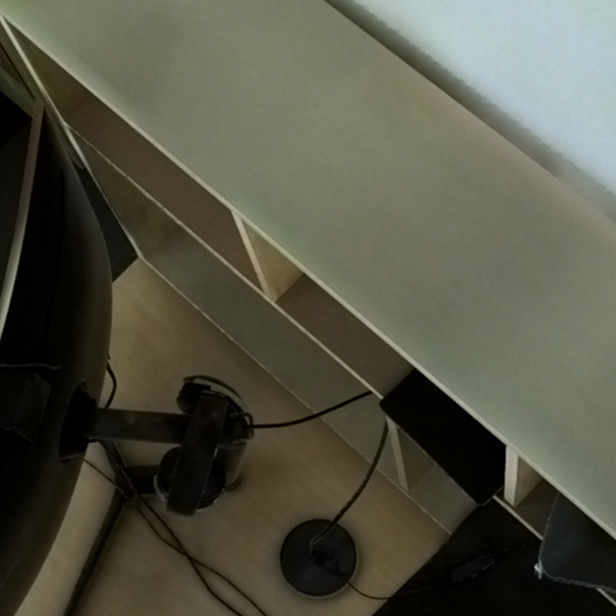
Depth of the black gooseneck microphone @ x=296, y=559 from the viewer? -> Along the camera's viewing axis, the black gooseneck microphone @ x=296, y=559 is 2.09 m out.
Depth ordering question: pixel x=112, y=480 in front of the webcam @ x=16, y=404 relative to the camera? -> Nope.
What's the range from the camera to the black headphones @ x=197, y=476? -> From the look of it, the black headphones @ x=197, y=476 are 1.87 m from the camera.
